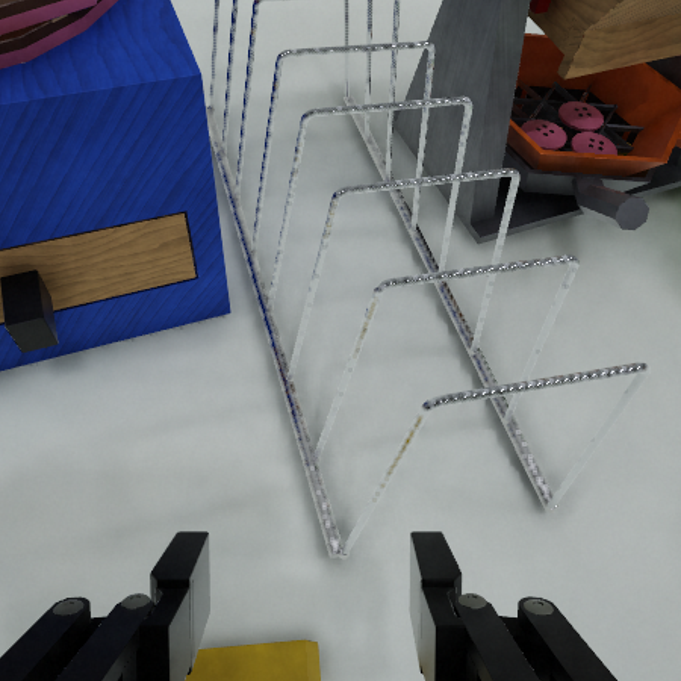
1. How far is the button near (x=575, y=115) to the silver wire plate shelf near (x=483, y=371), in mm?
Approx. 157 millimetres.
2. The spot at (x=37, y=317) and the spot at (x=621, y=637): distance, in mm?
Approx. 221 millimetres.
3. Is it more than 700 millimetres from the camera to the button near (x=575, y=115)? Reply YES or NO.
NO.
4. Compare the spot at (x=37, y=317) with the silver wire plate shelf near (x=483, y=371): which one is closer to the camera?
The spot at (x=37, y=317).
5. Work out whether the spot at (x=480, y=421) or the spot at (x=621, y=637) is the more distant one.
The spot at (x=480, y=421).
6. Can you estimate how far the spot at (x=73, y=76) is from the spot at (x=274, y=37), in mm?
Approx. 259 millimetres.
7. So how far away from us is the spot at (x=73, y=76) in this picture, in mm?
Approx. 166 millimetres.
